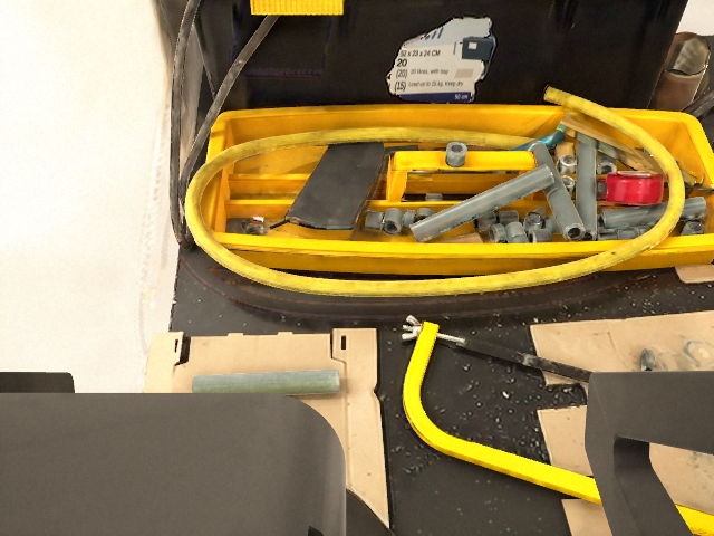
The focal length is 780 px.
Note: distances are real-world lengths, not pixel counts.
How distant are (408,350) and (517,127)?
29.9 cm

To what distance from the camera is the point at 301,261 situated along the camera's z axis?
2.359 feet

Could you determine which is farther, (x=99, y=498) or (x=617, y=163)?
(x=617, y=163)

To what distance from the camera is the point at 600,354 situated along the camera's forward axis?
0.669 m

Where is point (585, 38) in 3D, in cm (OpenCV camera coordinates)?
(22.6, -22.7, 77.2)

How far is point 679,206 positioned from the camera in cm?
70.5

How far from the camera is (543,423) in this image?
62.5 centimetres

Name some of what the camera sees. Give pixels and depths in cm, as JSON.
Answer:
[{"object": "dark grey slab", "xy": [345, 194], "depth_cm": 75.5}, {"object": "yellow hacksaw", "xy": [550, 476], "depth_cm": 58.4}, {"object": "yellow hose", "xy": [308, 287], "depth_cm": 65.2}]

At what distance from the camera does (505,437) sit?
2.033ft

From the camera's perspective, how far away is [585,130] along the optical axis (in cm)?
79.1

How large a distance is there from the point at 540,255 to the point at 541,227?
83 millimetres

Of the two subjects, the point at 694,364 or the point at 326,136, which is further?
the point at 326,136

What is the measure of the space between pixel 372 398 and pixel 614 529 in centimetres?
52.0

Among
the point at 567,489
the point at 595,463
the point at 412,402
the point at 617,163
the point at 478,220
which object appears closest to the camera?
the point at 595,463

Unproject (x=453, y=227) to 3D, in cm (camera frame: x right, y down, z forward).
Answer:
(9.1, -3.8, 73.5)

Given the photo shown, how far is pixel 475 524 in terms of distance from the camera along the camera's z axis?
57.4cm

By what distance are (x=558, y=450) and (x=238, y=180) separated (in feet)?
1.302

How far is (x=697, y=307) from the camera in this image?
0.706m
